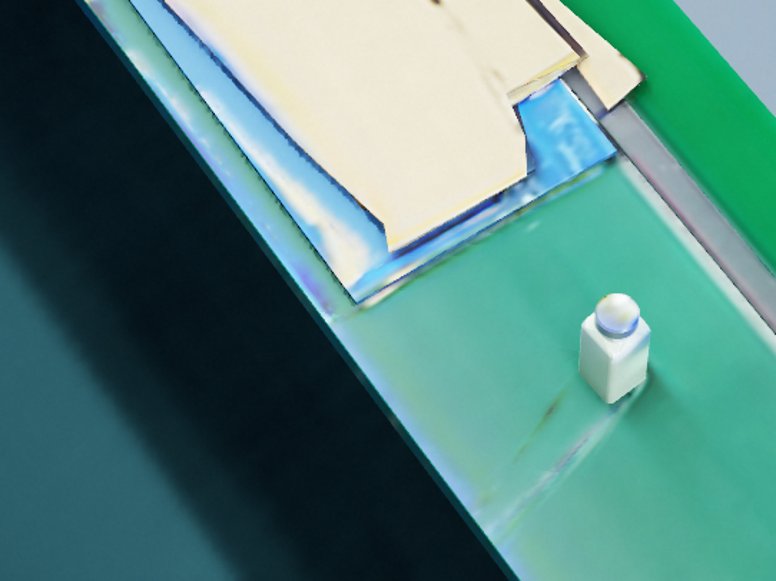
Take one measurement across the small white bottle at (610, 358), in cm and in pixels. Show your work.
Physical size ≈ 6.1 cm
Opposite edges: (579, 356), (647, 362)
Size in pixels = √((647 - 579)² + (362 - 356)²) = 68 px
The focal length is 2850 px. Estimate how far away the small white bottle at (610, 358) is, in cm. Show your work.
Distance = focal length × physical size / size in pixels = 2850 × 6.1 / 68 = 255.7 cm
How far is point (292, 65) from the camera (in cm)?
277.6
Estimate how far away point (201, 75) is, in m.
2.791
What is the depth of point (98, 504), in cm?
345.6
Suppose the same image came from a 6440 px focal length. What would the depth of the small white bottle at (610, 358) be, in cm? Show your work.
Distance = focal length × physical size / size in pixels = 6440 × 6.1 / 68 = 577.7 cm
